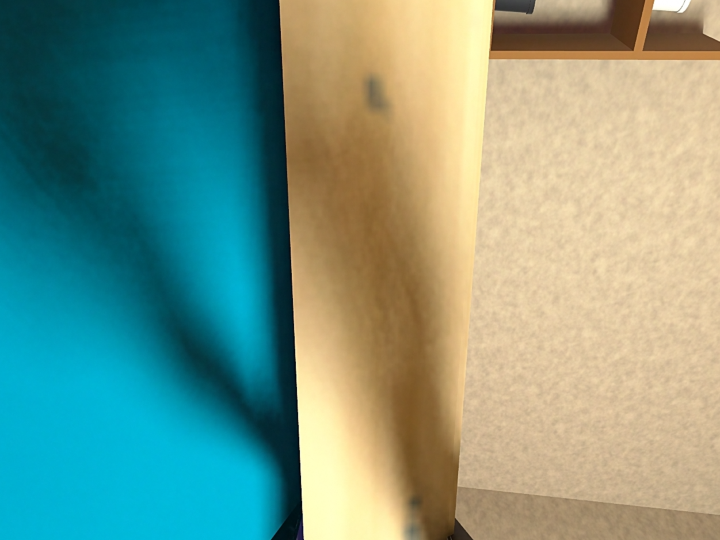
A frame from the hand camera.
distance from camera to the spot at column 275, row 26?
As far as I can tell, the spot at column 275, row 26 is 104 mm from the camera.
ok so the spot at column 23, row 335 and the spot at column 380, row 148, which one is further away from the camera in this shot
Of the spot at column 23, row 335 and the spot at column 380, row 148, the one with the larger depth is the spot at column 23, row 335.
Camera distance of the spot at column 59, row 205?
The range from the camera to the spot at column 59, row 205 is 111 mm.
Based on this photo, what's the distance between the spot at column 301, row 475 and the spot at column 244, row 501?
The spot at column 244, row 501 lies at a distance from the spot at column 301, row 475 of about 45 mm.
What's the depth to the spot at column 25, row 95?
The spot at column 25, row 95 appears at a camera distance of 104 mm.
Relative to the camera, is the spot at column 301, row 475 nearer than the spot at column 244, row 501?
yep
